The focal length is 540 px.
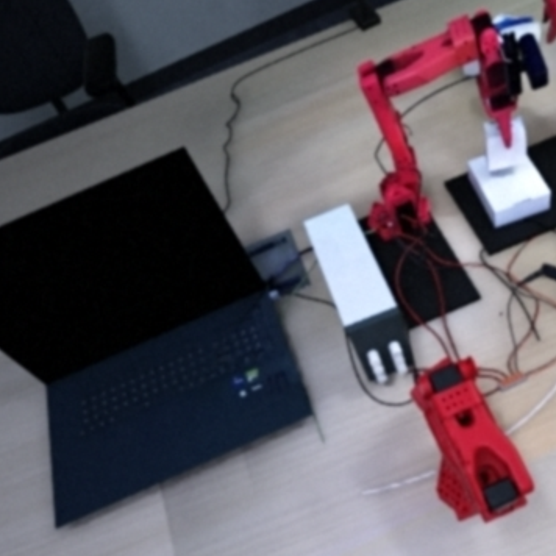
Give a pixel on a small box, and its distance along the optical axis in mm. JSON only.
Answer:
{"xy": [492, 149], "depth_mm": 848}

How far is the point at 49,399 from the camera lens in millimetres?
950

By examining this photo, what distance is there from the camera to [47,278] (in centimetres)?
86.4

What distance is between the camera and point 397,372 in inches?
30.30

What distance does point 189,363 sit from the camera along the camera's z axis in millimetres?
892

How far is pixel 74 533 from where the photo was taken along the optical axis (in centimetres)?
79.9

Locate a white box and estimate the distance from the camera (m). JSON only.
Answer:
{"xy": [520, 188], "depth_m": 0.859}

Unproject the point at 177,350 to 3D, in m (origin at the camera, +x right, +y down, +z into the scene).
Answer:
(-0.153, 0.125, 0.918)

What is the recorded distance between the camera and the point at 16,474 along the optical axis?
90.8 centimetres

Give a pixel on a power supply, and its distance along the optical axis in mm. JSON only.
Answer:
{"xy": [356, 277], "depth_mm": 735}

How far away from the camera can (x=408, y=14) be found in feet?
4.494

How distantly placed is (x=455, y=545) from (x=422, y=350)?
0.960ft

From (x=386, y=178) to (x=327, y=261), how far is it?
23.6cm

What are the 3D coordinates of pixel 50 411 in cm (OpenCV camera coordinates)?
(-35.1, 22.3, 93.2)

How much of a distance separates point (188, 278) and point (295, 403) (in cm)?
26.5

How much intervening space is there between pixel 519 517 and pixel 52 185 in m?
1.219

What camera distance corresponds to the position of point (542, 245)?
823mm
